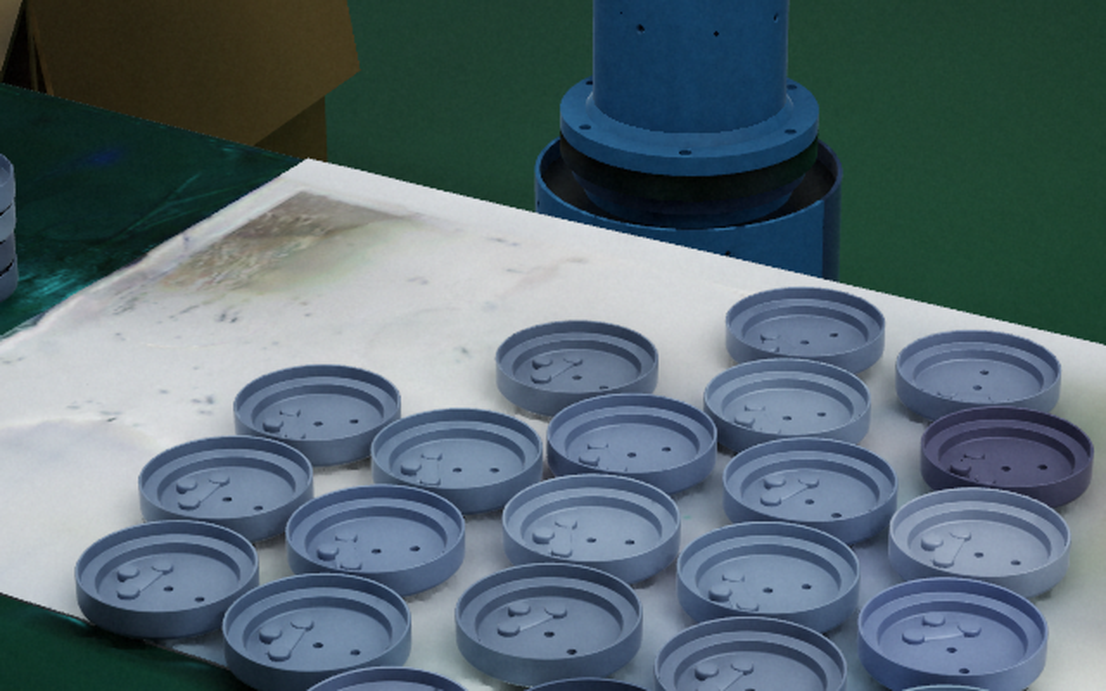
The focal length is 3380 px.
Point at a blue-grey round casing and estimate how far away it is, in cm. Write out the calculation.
Pixel: (712, 586)
Endpoints: (675, 567), (860, 582)
Size in the image = √((860 - 675)² + (582 - 567)²) = 186 px
Actual size ≈ 6.6 cm
Distance from the camera = focal length · actual size / size in the image = 3380 · 6.6 / 186 = 119.9 cm
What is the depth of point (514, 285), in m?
1.416
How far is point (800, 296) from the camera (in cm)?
138.0
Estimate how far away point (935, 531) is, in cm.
121.7
